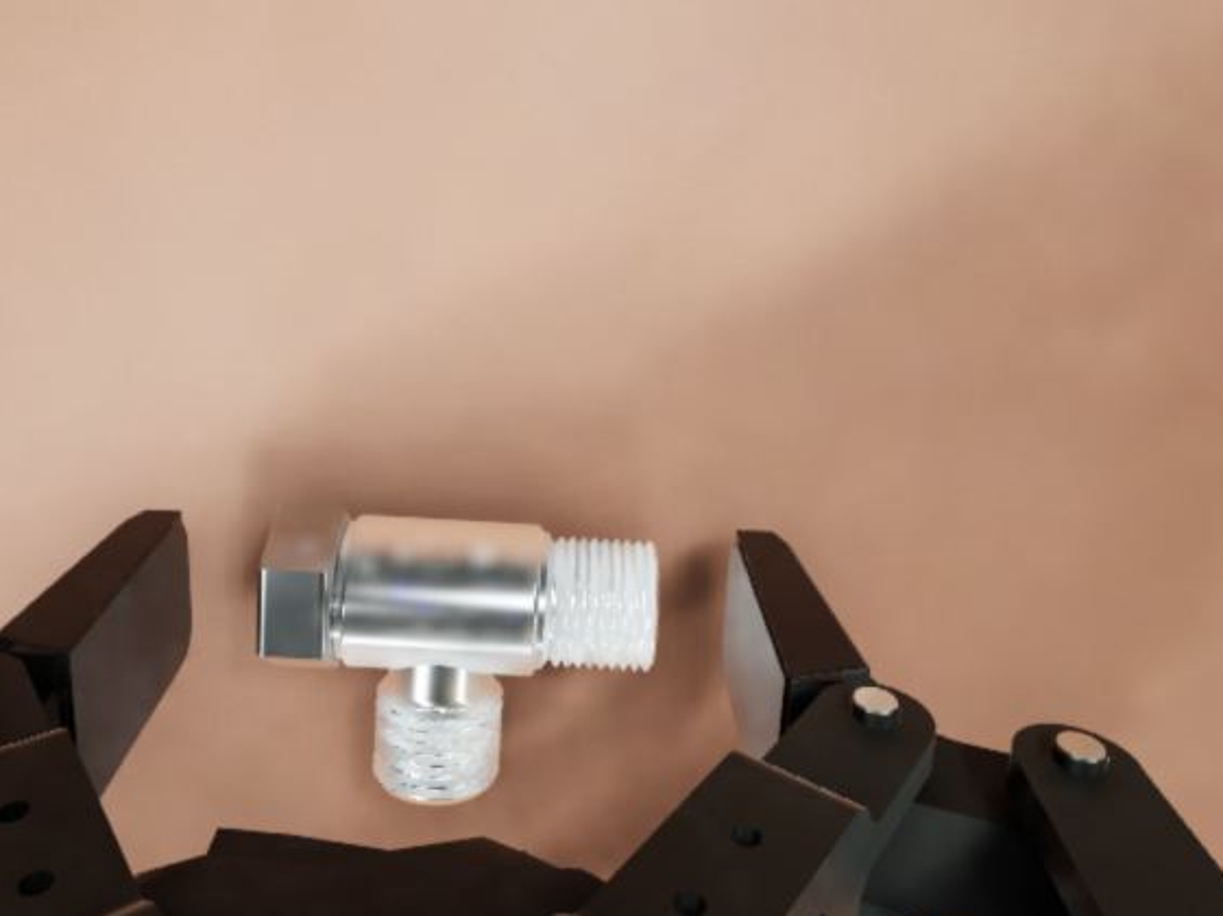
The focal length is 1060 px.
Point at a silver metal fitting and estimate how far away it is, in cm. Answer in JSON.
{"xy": [474, 605], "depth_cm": 14.9}
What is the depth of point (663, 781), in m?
0.174
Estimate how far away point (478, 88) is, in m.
0.163
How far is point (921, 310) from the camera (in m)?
0.167
